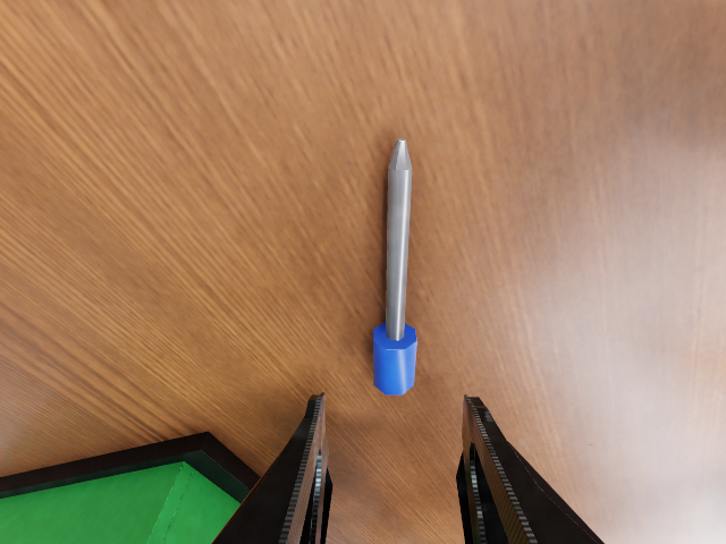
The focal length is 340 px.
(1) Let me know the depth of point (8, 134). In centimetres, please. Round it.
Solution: 10 centimetres.
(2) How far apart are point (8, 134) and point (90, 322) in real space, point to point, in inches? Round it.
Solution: 3 inches.
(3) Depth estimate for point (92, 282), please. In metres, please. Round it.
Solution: 0.13 metres.
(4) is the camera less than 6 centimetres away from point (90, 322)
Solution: No.
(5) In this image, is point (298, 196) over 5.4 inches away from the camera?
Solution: No.
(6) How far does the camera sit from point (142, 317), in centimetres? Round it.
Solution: 14 centimetres.
